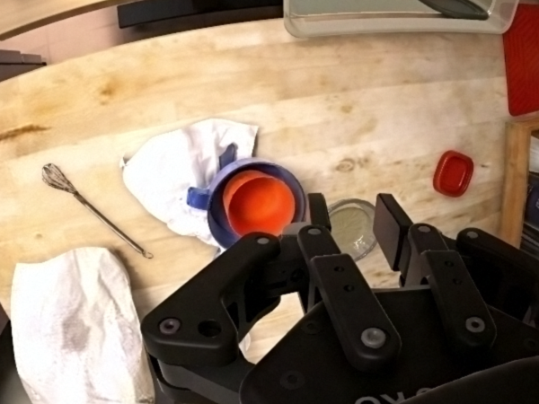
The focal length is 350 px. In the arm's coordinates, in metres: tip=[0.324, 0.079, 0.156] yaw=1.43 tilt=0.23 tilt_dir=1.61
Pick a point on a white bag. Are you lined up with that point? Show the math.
White bag: at (86, 359)
Going straight down, the gripper lands at: (262, 132)
Gap right in the image ≈ -0.232 m
Gap up in the image ≈ -0.233 m
Image right, in the arm's axes = (cos(yaw), sin(yaw)) = (cos(1.43), sin(1.43)) = (0.140, 0.990)
Image up, in the arm's axes = (-sin(yaw), cos(yaw)) = (-0.990, 0.140)
Move = gap right × image right + gap up × image up = -0.232 × (0.140, 0.990) + (-0.233) × (-0.990, 0.140) = (0.198, -0.262) m
New position = tip + move = (0.324, 0.079) + (0.198, -0.262) = (0.522, -0.183) m
Distance to move = √(0.198² + (-0.262)²) = 0.328 m
Lined up (within 0.02 m)? 0.328 ≥ 0.02, so no
